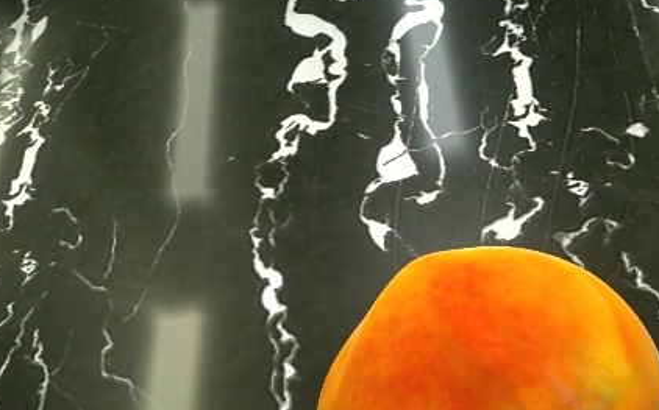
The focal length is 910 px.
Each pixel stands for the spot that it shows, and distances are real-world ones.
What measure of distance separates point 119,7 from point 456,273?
26.4 cm

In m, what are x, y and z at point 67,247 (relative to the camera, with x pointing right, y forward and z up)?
(-0.093, 0.327, -0.015)

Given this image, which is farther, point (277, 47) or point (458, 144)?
point (277, 47)

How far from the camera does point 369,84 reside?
342 mm

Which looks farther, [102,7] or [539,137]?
[102,7]

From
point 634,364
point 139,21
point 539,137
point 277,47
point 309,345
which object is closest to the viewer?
point 634,364

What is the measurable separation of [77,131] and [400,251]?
0.490 ft

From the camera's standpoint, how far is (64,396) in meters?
0.29

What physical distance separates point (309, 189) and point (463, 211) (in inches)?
2.16

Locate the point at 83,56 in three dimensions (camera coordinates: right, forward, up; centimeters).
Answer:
(-10.5, 39.3, 6.3)

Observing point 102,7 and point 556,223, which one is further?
point 102,7

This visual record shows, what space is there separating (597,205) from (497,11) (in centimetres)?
10.1

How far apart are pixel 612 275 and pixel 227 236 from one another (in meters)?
0.13

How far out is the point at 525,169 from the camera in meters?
0.30

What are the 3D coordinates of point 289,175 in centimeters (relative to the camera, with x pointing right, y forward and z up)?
(-1.4, 32.3, 1.0)

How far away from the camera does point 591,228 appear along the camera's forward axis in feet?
0.92

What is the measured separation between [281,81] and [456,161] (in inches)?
3.27

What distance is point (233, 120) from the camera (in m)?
0.35

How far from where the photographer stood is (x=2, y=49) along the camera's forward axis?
1.348 feet

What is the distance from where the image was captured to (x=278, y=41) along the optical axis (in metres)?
0.37

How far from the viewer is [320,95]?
13.55 inches

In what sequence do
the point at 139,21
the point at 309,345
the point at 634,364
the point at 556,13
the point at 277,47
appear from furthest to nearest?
the point at 139,21
the point at 277,47
the point at 556,13
the point at 309,345
the point at 634,364

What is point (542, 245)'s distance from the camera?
0.917ft
